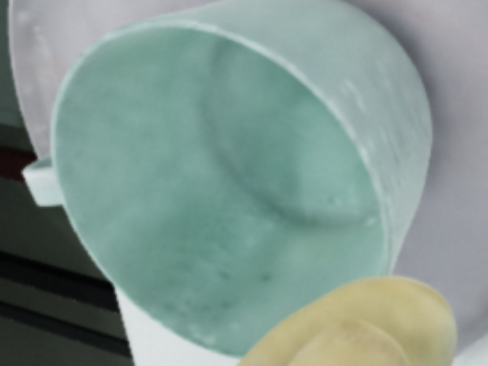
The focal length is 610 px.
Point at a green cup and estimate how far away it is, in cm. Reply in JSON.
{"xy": [273, 121], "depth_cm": 27.0}
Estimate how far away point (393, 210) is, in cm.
17.8
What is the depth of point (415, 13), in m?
0.229
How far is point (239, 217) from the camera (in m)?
0.287
